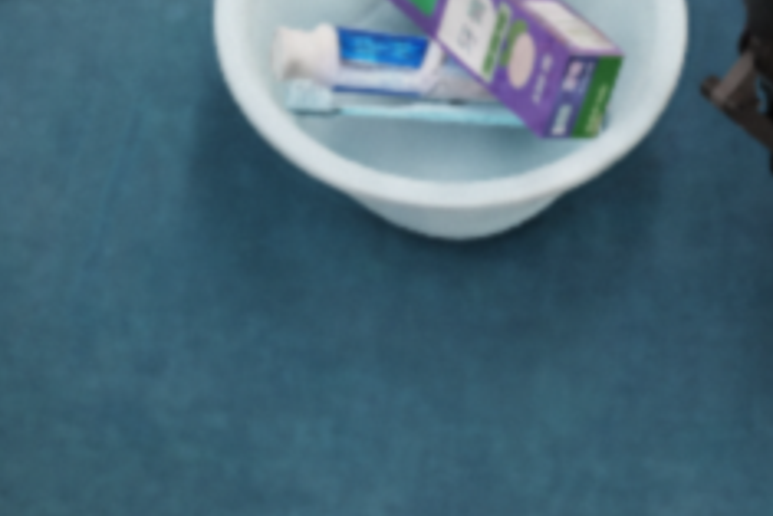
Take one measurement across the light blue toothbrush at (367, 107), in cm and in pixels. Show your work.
Real span ≈ 12.6 cm
Edges: (286, 97), (503, 124)
Span in the image = √((503 - 286)² + (124 - 97)²) = 219 px
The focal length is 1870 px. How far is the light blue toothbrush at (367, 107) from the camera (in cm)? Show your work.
Depth = focal length × real span / span in the image = 1870 × 12.6 / 219 = 107.6 cm
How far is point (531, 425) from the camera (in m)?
1.013
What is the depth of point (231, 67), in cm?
99.0
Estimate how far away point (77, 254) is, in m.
1.038
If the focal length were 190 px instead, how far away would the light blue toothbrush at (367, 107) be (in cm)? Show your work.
Depth = focal length × real span / span in the image = 190 × 12.6 / 219 = 10.9 cm
